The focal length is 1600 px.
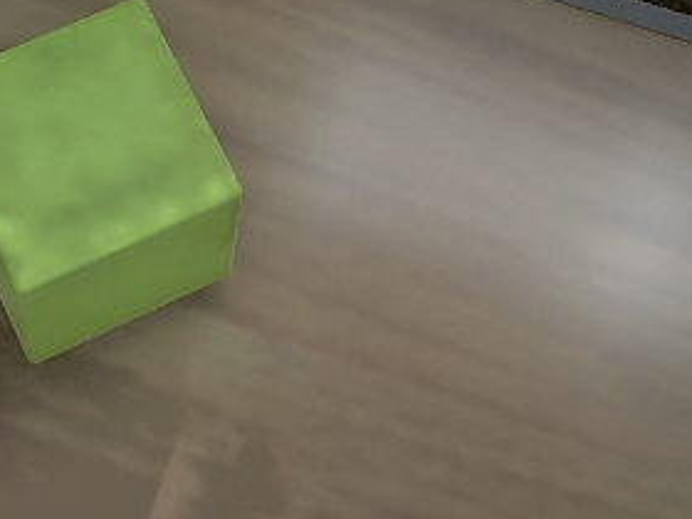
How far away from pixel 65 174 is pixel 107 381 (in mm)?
60

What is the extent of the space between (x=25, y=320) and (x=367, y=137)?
113 millimetres

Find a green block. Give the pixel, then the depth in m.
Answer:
(70, 218), 0.349 m

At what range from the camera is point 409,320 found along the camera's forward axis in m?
0.405

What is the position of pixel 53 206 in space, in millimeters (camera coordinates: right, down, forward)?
(-64, -12, 350)

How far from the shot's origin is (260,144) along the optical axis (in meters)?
0.422

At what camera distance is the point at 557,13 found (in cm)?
45.0

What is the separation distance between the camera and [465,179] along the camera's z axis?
424 millimetres

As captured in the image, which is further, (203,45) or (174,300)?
(203,45)

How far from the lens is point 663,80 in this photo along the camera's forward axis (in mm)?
444

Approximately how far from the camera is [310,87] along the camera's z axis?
0.431 m

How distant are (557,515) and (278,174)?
112 millimetres

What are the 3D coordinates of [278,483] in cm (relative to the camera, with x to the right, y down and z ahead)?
(-1.6, 5.4, 38.3)

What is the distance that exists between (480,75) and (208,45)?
7.3 centimetres

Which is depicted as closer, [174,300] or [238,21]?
[174,300]

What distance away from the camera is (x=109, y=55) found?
368 millimetres

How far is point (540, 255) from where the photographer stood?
0.417m
